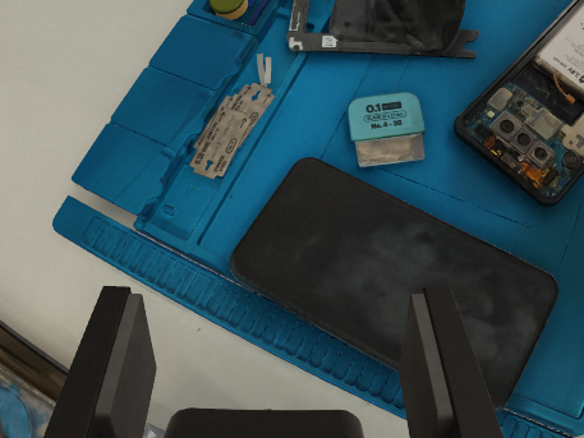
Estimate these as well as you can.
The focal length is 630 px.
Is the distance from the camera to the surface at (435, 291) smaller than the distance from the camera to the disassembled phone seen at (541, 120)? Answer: yes
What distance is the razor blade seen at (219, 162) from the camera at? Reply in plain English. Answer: The razor blade seen at (219, 162) is at a depth of 335 mm.
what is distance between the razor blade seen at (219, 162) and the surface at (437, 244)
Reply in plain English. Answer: Measured in 3D, the distance from the razor blade seen at (219, 162) to the surface at (437, 244) is 123 mm.
